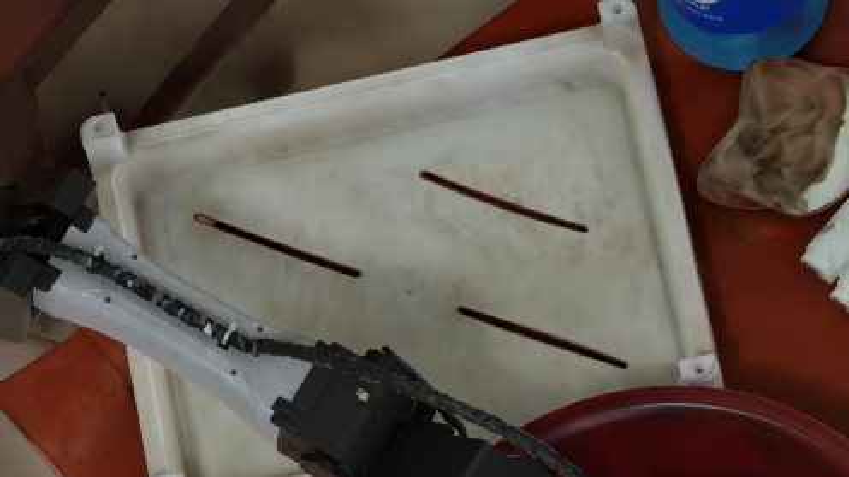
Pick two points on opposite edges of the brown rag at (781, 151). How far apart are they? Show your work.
True size: about 10.6 cm
Edge pixels: (769, 208), (803, 59)
Size in the image = sqrt((803 - 769)^2 + (208 - 59)^2) = 153 px
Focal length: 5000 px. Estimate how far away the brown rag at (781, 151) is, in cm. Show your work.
Distance = focal length * true size / size in the image = 5000 * 10.6 / 153 = 346.4 cm
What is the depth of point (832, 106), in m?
3.448
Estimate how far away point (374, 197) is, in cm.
347.9
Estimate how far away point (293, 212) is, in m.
3.479
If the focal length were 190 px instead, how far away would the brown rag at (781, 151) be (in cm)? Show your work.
Distance = focal length * true size / size in the image = 190 * 10.6 / 153 = 13.2 cm
